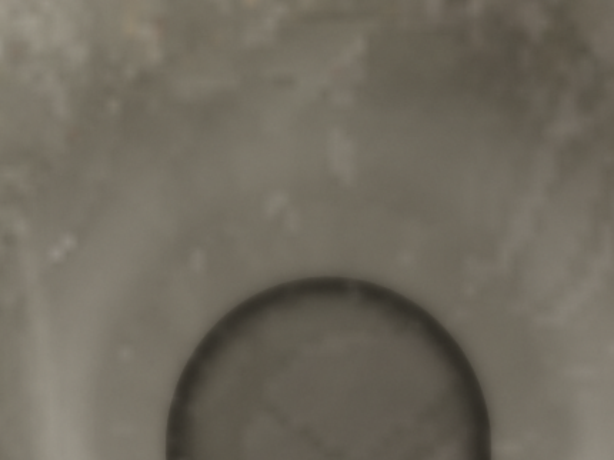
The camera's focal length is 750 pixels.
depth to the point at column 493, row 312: 162 millimeters.
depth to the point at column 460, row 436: 187 millimeters.
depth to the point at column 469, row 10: 81 millimeters.
